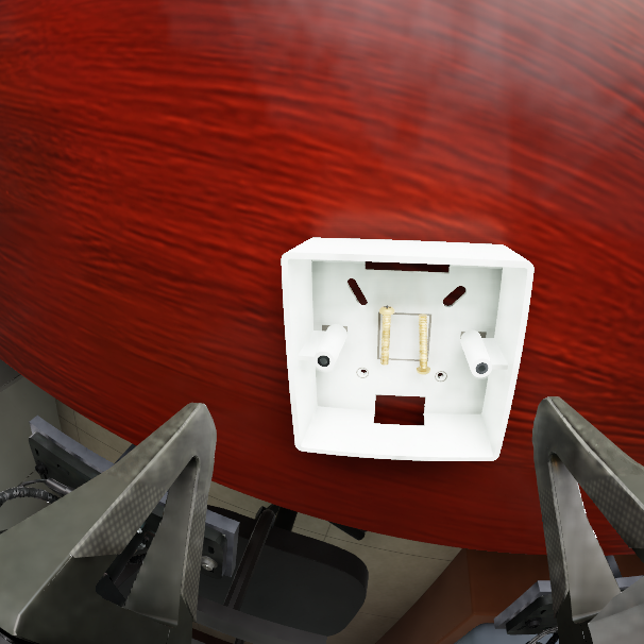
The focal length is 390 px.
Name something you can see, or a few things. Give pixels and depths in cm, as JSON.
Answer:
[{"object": "white socket back box", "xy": [489, 341], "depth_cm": 15.9}]

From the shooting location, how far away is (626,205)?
0.128 m

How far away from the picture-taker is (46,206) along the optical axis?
0.632ft

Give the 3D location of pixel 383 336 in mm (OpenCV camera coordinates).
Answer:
(26, 6, 167)

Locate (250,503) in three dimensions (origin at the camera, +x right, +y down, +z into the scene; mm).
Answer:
(-280, 682, 1350)

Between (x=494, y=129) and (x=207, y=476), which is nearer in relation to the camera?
(x=207, y=476)

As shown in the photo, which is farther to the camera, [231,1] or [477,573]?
[477,573]

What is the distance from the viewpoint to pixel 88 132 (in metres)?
0.169

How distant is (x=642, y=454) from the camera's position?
172 mm

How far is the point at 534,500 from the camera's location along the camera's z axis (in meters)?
0.198

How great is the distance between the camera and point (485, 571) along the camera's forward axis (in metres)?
1.106

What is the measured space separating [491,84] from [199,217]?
142 millimetres

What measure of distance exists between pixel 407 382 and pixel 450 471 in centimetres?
6.6

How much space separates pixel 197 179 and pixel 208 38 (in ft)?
0.220

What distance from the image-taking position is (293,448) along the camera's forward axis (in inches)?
8.38

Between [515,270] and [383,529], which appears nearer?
[515,270]

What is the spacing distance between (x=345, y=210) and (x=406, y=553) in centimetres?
152.3

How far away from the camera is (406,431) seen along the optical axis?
0.172 metres
